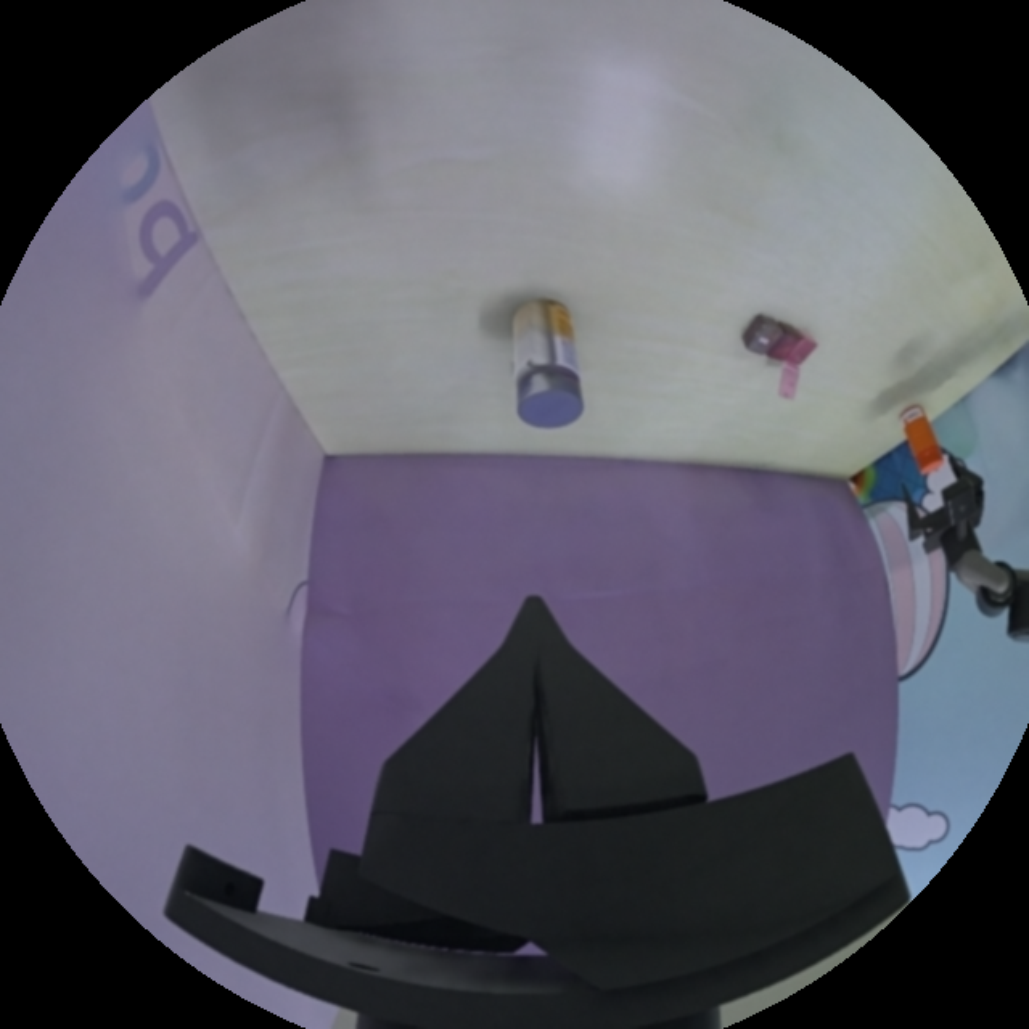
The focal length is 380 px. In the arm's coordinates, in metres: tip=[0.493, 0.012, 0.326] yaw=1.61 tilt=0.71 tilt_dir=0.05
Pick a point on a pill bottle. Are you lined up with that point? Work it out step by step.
Pill bottle: pixel (550, 328)
Going straight down, the gripper lands at: (516, 203)
Offset right in the picture ≈ 0.022 m
Offset up in the picture ≈ -0.096 m
Picture right, in the arm's axes = (cos(yaw), sin(yaw)) = (cos(1.61), sin(1.61)) = (-0.039, 0.999)
Picture up, in the arm's axes = (-sin(yaw), cos(yaw)) = (-0.999, -0.039)
Move = offset right × picture right + offset up × picture up = 0.022 × (-0.039, 0.999) + (-0.096) × (-0.999, -0.039) = (0.095, 0.026) m
Target = tip + move = (0.493, 0.012) + (0.095, 0.026) = (0.588, 0.038) m
Length of the move = √(0.095² + 0.026²) = 0.098 m
Lined up (within 0.02 m)? 0.098 ≥ 0.02, so no
